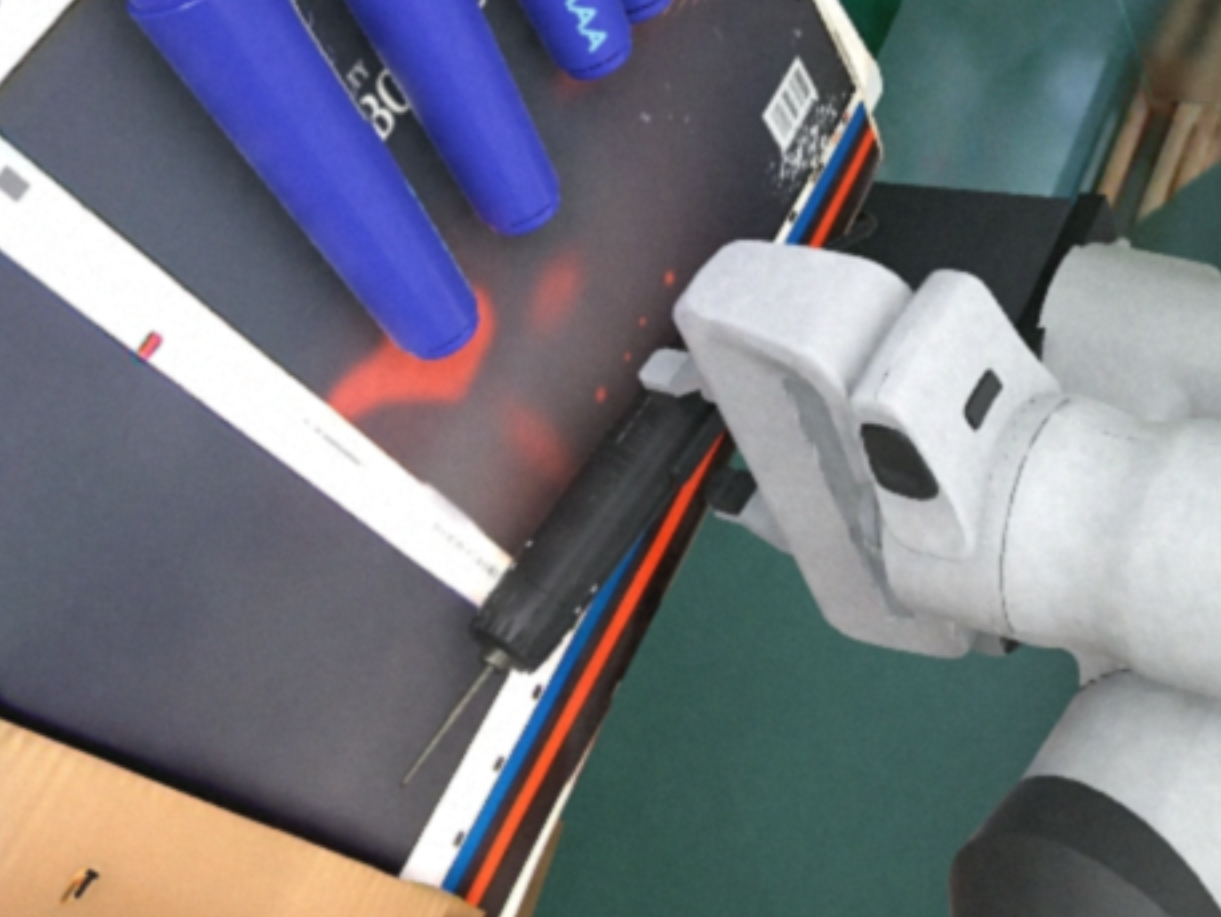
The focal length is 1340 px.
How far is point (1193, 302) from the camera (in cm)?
87.5
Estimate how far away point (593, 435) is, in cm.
56.9
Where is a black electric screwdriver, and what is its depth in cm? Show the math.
Location: (523, 635)
Endpoints: (513, 560), (583, 612)
Size in pixels = √((583 - 513)² + (612 - 560)²) = 87 px
Physical size ≈ 3.4 cm
Distance from the camera = focal length · physical size / size in pixels = 1340 · 3.4 / 87 = 52.4 cm
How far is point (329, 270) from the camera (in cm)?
44.5
